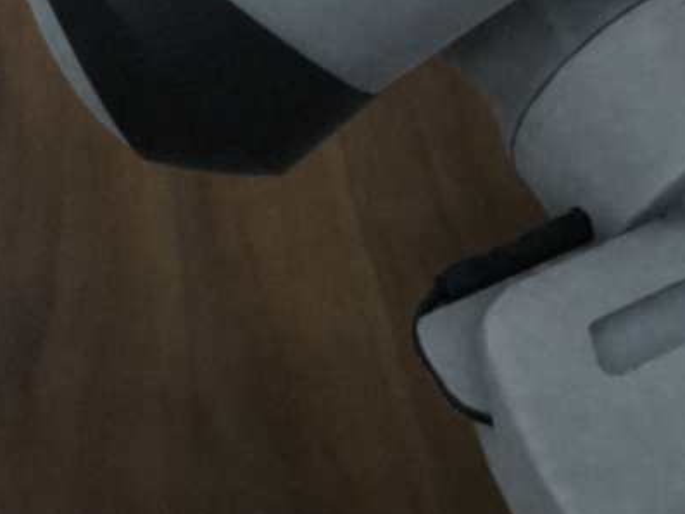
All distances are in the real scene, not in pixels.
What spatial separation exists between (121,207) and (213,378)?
0.09 metres

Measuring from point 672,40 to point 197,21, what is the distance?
0.421 ft

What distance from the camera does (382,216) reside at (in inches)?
21.33

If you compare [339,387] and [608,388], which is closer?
[608,388]

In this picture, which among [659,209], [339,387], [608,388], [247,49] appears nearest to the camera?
[247,49]

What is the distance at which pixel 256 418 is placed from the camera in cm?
48.0

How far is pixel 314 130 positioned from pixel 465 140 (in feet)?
0.73

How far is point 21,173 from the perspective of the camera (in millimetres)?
550

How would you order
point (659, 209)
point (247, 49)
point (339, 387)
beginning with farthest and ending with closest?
point (339, 387) → point (659, 209) → point (247, 49)

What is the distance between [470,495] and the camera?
463 mm

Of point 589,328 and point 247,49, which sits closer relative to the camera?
point 247,49

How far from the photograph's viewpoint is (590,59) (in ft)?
1.25

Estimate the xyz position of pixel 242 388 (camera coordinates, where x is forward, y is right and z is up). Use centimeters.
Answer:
(48.7, -3.4, -4.5)

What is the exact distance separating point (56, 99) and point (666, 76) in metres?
0.28

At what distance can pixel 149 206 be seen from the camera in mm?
541

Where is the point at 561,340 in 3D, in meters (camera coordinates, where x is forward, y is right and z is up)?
(0.353, 0.054, -0.021)

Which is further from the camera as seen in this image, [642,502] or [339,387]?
[339,387]

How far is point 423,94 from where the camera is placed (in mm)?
586

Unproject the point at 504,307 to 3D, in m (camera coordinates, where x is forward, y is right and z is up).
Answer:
(0.357, 0.040, -0.013)

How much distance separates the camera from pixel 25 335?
499 millimetres

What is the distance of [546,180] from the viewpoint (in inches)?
15.78

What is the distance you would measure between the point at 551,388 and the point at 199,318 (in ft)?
0.63

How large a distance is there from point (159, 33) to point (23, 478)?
19.6 cm
